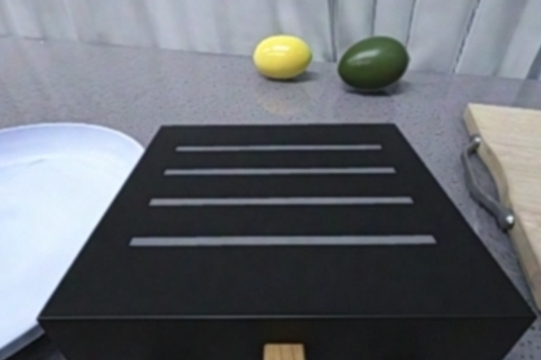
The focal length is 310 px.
For a two-finger grasp, how wide is the yellow lemon? [m] Number only. 0.052
Please estimate the real-world length of the yellow lemon, taking its longest visible dimension. [m] Number only. 0.078
Give the depth of the dark green lime at (369, 57) relative to the camera. [m] Number only. 0.365
How far is the dark green lime at (369, 57) located from the yellow lemon at (289, 50)? [m] Number only. 0.103
